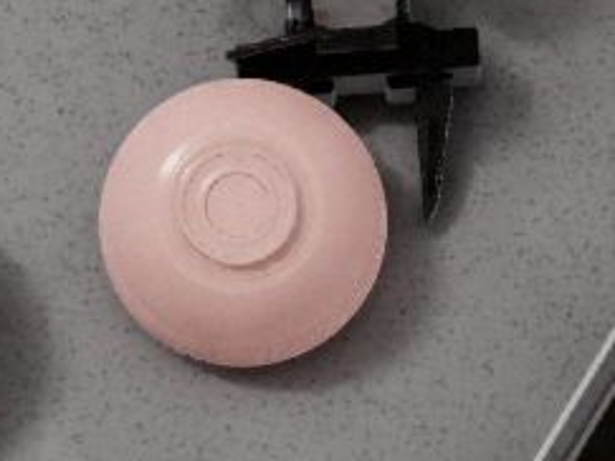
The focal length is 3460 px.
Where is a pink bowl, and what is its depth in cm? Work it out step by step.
Position in the image: (267, 170)
Edges: (98, 222), (386, 222)
Size in the image = 386 - 98 = 288 px
True size ≈ 14.4 cm
Depth = focal length · true size / size in the image = 3460 · 14.4 / 288 = 173.0 cm
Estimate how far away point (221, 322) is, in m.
1.701
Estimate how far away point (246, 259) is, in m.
1.680
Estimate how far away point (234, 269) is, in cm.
168.6
